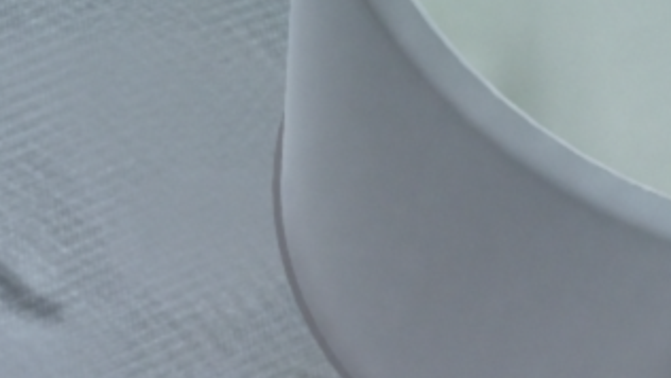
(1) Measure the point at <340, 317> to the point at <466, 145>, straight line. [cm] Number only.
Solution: 6.9
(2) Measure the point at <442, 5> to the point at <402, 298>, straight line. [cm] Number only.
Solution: 6.5
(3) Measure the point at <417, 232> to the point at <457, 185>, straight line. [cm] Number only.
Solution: 1.6
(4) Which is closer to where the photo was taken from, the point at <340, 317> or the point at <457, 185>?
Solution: point at <457, 185>
